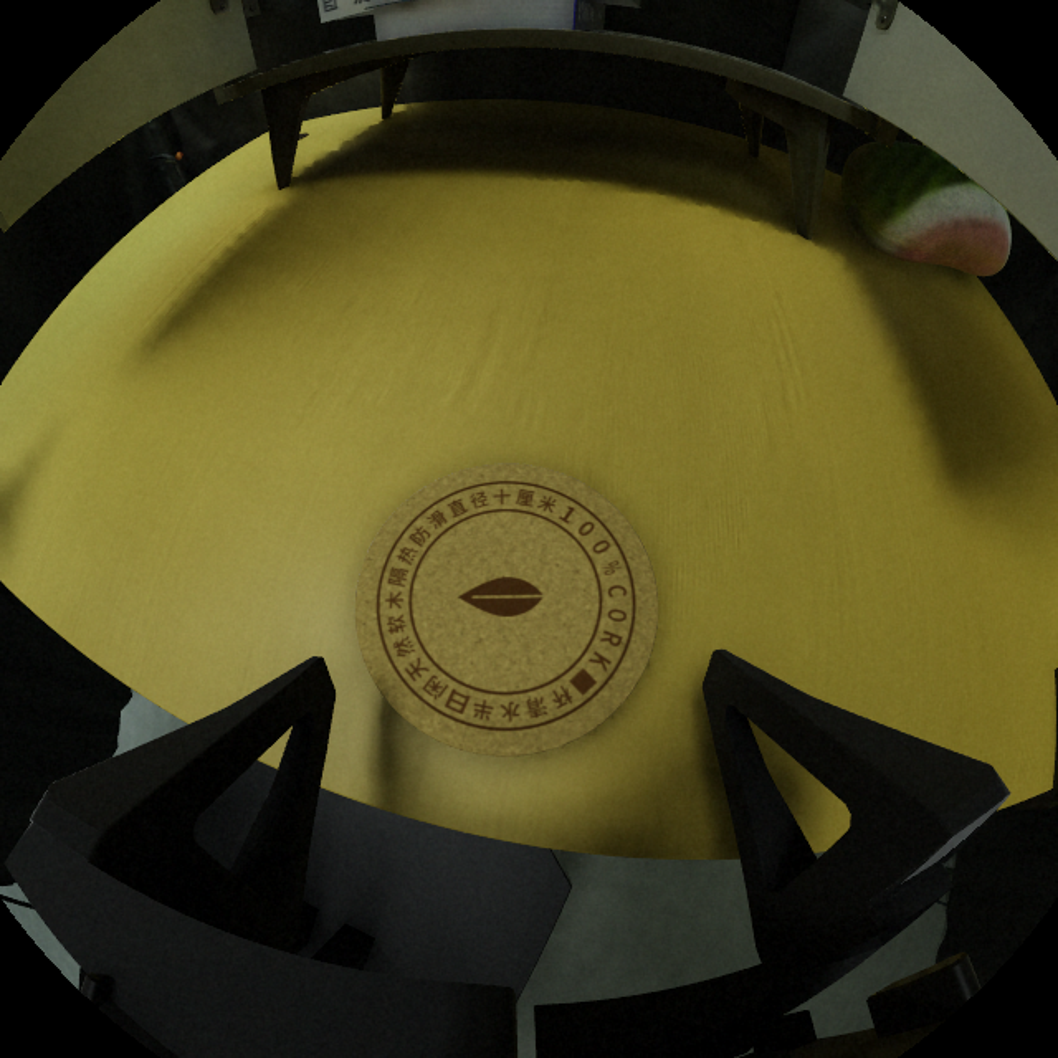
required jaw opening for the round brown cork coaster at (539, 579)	9.8 centimeters
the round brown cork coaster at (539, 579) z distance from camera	14.1 centimeters
